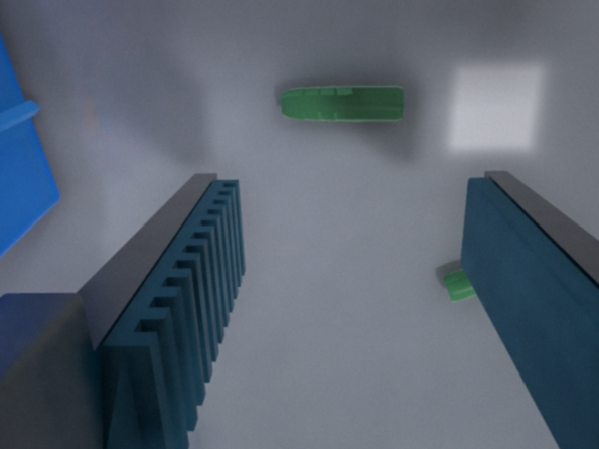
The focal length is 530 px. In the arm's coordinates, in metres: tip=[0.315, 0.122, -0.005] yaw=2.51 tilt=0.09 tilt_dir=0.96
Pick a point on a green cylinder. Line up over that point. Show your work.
Green cylinder: at (335, 110)
Going straight down, the gripper lands at: (345, 161)
Gap right in the image ≈ -0.002 m
Gap up in the image ≈ 0.012 m
Image right, in the arm's axes = (cos(yaw), sin(yaw)) = (cos(2.51), sin(2.51)) = (-0.807, 0.590)
Image up, in the arm's axes = (-sin(yaw), cos(yaw)) = (-0.590, -0.807)
Move = gap right * image right + gap up * image up = -0.002 * (-0.807, 0.590) + 0.012 * (-0.590, -0.807) = (-0.005, -0.011) m
Target = tip + move = (0.315, 0.122) + (-0.005, -0.011) = (0.310, 0.111) m
Length of the move = sqrt((-0.005)^2 + (-0.011)^2) = 0.012 m
Lined up before the move (within 0.02 m)? 0.012 < 0.02, so yes
